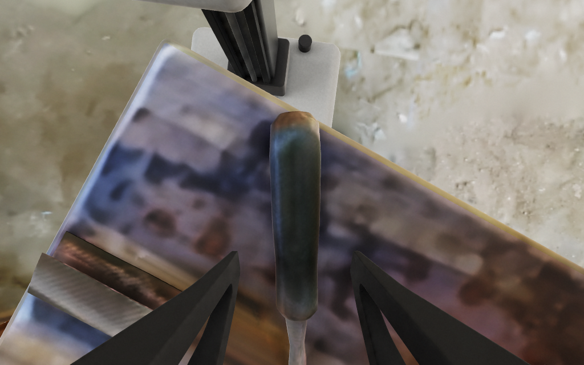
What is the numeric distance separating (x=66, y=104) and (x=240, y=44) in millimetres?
909

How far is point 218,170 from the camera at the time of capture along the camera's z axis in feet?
0.450

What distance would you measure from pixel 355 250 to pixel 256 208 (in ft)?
0.215

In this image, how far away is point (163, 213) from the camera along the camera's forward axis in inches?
5.41

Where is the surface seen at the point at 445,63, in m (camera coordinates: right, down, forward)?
(0.601, -0.467, 0.879)

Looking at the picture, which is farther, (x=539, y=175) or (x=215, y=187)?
(x=539, y=175)

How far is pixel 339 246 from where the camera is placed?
5.42 inches

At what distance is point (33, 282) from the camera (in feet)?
0.429

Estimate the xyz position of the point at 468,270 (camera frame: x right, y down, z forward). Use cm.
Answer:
(10.8, 5.4, 13.8)

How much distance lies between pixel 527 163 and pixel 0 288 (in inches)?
84.58

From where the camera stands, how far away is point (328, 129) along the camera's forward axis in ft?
0.450

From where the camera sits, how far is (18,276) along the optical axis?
2.935ft

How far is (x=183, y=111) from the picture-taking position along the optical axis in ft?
0.448

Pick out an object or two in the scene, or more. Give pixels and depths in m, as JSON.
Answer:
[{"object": "curved grey-brown sheet", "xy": [110, 299], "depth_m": 0.129}, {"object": "dark handled chisel", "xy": [303, 194], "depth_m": 0.113}]

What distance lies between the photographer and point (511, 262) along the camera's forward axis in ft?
0.452

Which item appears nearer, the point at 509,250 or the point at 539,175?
the point at 509,250

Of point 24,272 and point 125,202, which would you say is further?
point 24,272

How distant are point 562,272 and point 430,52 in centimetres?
100.5
